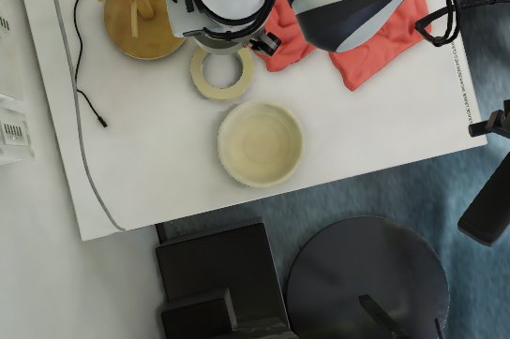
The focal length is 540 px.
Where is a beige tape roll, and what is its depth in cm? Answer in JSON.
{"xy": [198, 75], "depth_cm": 96.6}
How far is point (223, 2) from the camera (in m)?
0.547
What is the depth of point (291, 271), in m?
1.750
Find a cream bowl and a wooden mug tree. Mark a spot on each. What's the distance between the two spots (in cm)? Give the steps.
Cream bowl: pixel (254, 142), depth ≈ 98.8 cm
Wooden mug tree: pixel (138, 23), depth ≈ 98.2 cm
Difference in the image plane ≈ 30.3 cm
Depth difference = 98.8 - 98.2 = 0.6 cm
Straight-line distance = √(difference in the image plane² + depth difference²) = √(30.3² + 0.6²) = 30.3 cm
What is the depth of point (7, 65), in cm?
69.8
